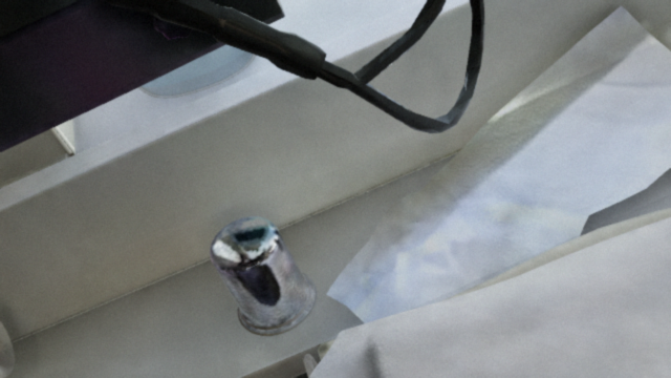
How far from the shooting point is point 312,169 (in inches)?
24.46

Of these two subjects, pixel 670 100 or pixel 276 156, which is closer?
pixel 670 100

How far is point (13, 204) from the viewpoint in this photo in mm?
590

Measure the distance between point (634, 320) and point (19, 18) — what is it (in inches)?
8.45

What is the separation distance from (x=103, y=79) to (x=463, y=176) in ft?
0.868

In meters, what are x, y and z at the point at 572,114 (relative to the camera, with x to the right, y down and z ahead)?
(0.131, -0.041, 0.566)

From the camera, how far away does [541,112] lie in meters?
0.569

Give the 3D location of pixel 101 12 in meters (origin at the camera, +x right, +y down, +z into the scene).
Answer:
(-0.075, -0.057, 0.328)

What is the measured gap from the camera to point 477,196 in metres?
0.552

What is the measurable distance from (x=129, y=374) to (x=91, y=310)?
0.066 metres

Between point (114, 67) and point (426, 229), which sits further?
point (426, 229)

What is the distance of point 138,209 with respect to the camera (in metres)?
0.612

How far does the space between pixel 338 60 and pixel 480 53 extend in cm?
18.4

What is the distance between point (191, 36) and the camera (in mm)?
337

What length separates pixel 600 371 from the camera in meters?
0.305

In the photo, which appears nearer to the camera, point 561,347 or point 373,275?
point 561,347

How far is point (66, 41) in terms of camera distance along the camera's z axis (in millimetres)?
331

